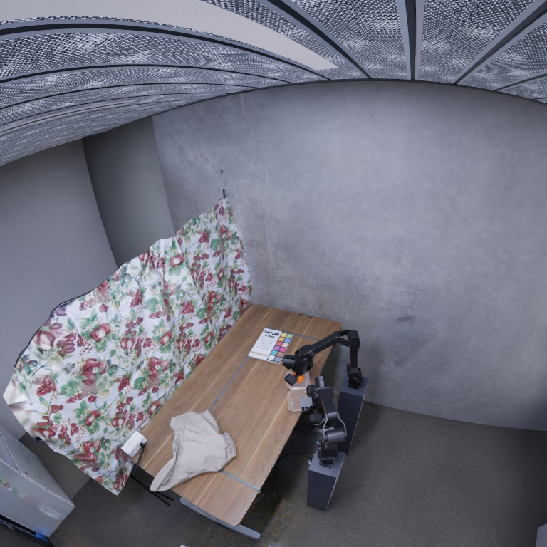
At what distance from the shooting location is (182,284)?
1.504 meters

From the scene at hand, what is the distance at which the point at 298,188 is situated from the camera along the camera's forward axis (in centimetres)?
161.7

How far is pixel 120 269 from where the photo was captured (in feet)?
3.638

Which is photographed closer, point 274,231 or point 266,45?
point 266,45

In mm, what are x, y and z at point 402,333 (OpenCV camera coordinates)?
(875, 410, 1761)

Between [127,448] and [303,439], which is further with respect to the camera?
[303,439]

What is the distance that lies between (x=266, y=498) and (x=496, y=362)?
6.253 feet

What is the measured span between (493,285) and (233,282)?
5.645ft

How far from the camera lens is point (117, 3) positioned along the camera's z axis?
19.1cm

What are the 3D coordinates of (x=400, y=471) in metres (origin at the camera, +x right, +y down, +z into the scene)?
(0.970, 1.514, 1.635)

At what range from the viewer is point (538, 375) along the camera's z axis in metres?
1.328

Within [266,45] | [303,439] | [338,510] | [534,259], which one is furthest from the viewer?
[303,439]

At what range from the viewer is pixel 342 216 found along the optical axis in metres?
1.575

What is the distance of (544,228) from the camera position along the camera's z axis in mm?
996

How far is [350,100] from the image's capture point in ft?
3.992

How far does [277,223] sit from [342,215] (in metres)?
0.444

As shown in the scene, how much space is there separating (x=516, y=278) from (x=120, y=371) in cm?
216.4
